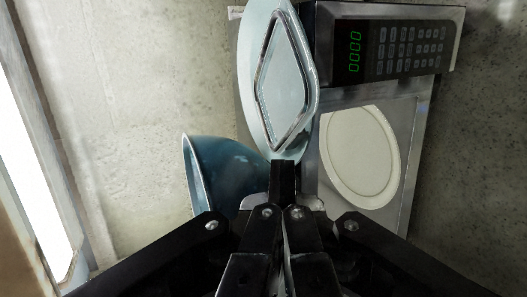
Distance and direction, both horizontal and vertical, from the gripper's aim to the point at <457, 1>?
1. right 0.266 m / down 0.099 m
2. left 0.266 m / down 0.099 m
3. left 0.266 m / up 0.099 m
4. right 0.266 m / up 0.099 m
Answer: 4
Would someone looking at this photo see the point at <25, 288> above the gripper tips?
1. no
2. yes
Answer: 1
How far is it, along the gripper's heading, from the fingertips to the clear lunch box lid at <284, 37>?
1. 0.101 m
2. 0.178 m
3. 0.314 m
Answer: 2
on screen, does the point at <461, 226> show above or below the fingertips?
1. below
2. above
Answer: 1
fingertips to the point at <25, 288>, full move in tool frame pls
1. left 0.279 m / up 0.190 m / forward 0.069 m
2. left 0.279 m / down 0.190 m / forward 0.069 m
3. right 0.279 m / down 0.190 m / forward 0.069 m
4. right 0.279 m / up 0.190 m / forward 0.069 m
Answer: 2
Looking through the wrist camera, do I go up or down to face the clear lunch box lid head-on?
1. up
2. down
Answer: 1
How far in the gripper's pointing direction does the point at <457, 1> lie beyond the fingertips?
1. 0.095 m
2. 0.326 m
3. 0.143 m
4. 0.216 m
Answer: 2
